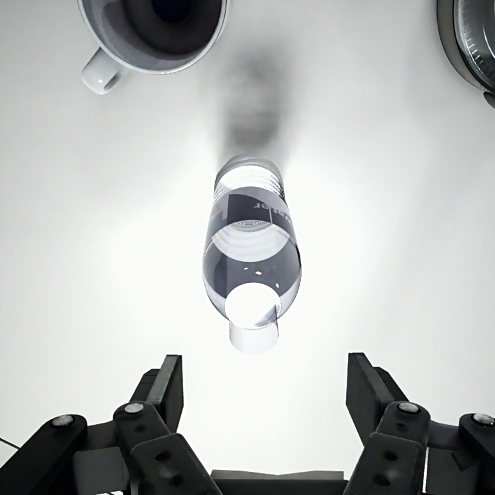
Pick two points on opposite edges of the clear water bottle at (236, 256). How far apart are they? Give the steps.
True size ≈ 6.0 cm
Edge pixels: (201, 265), (297, 243)
Apparent size = sqrt((297 - 201)^2 + (265 - 243)^2) = 98 px
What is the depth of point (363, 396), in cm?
15.0
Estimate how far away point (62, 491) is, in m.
0.12
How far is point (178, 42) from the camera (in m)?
0.36
